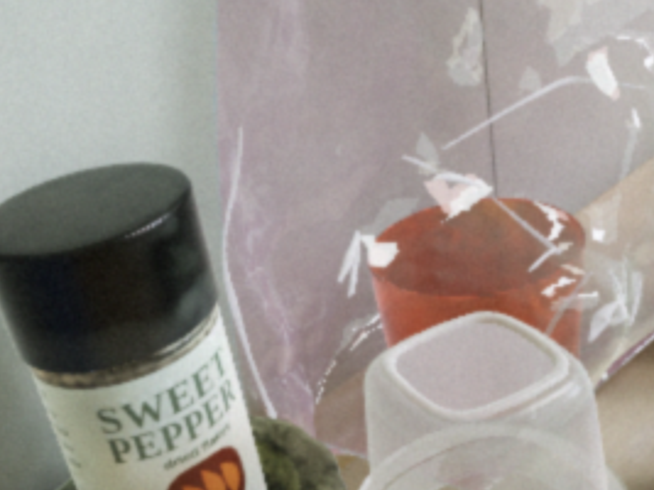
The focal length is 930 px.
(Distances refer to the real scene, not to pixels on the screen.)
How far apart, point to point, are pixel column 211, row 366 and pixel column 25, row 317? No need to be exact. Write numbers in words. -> Four centimetres
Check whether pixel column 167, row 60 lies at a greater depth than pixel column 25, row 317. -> Yes
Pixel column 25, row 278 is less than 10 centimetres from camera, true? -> No
